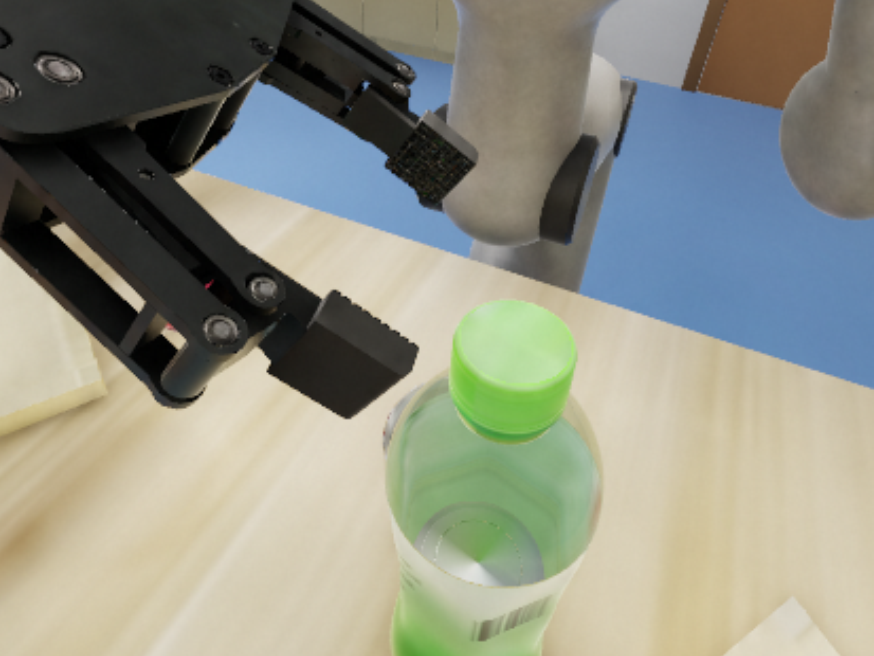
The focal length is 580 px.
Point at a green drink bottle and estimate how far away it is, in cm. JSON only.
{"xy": [456, 485], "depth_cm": 14.1}
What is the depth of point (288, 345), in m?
0.094
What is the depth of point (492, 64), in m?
0.439
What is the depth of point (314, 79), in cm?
14.7
